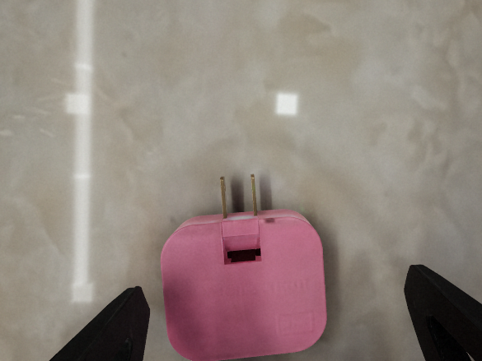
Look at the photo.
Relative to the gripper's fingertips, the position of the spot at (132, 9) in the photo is higher.
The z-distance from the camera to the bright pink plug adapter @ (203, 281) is 109 millimetres.
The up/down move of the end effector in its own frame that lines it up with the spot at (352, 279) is 25 millimetres down.
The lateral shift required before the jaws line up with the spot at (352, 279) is 39 millimetres right.
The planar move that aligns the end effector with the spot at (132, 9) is 58 millimetres left and 85 millimetres up.
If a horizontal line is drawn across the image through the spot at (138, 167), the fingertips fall below it.
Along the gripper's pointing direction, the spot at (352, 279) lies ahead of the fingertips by 23 millimetres.
